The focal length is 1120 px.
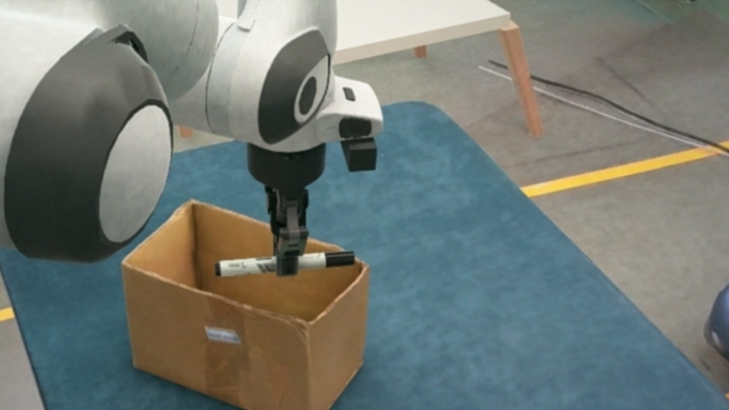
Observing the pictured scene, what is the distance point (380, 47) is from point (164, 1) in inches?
77.86

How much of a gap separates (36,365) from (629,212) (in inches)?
73.39

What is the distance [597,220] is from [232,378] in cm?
173.5

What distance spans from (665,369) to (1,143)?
3.279 feet

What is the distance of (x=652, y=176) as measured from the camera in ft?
9.709

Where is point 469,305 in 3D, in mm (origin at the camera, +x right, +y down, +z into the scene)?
(131, 125, 1399)

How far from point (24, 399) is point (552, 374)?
4.352 feet

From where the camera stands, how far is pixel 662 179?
2.949 metres

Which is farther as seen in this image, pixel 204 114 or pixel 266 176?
pixel 266 176

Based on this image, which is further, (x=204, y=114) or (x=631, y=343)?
(x=631, y=343)

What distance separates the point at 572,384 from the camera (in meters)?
1.294

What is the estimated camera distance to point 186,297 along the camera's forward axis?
1.183 meters

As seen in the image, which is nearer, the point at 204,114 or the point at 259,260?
the point at 204,114

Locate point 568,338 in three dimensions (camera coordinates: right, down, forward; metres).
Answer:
(0.245, 0.161, 1.355)

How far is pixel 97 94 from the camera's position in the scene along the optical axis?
1.621 feet

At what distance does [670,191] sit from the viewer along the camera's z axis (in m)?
2.908

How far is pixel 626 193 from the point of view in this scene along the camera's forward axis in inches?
113.96

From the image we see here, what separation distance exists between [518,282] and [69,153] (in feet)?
3.325

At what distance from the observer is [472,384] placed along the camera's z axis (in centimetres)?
129.0

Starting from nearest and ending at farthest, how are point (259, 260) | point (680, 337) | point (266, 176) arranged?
point (266, 176), point (259, 260), point (680, 337)

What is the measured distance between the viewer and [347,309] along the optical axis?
119.7 cm

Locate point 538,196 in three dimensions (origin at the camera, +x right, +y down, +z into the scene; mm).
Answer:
(444, -22, 2872)

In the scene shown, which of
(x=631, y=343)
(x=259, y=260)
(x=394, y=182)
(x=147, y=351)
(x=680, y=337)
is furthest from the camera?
(x=680, y=337)
